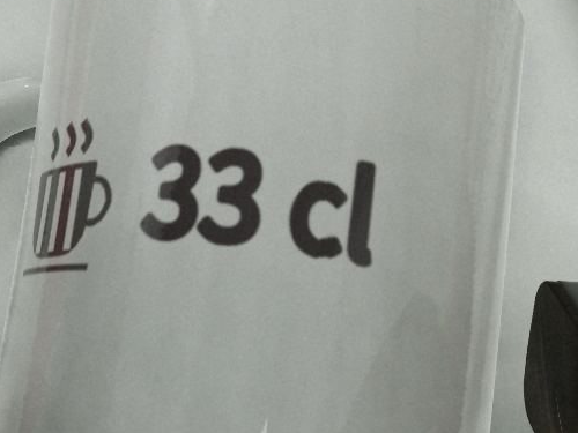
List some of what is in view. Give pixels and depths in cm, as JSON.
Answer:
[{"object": "white mug", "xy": [191, 236], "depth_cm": 14.9}]

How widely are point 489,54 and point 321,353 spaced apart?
55mm

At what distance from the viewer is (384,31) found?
15.8 cm

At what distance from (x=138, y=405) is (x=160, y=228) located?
0.02 meters

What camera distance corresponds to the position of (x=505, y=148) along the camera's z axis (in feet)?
0.57

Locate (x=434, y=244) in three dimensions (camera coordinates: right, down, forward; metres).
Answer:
(0.020, 0.004, 0.157)

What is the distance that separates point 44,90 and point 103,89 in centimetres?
2.1

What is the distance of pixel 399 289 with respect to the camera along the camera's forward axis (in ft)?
0.50

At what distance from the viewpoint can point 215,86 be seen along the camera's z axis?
153 millimetres

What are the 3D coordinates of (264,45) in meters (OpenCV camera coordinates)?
(-0.003, -0.024, 0.154)

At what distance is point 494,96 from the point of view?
0.17m

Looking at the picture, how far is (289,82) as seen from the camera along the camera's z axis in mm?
153

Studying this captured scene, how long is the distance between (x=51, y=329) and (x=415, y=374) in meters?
0.05

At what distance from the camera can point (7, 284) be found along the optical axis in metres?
0.22

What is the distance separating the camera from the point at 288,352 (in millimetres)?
145
